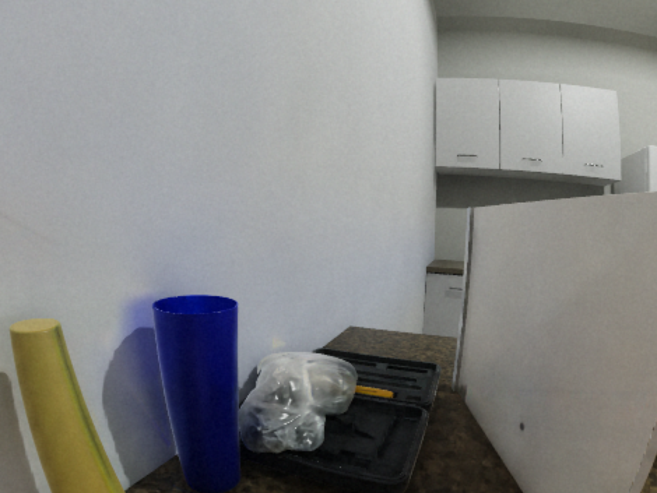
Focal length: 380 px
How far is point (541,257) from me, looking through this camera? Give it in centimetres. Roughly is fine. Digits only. 27
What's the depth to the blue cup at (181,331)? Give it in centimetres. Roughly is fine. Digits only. 23
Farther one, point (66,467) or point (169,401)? point (169,401)
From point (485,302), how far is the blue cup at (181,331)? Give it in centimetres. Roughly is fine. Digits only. 31
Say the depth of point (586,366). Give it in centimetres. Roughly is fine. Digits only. 19
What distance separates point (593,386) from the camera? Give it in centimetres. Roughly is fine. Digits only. 18
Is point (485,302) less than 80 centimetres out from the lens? Yep
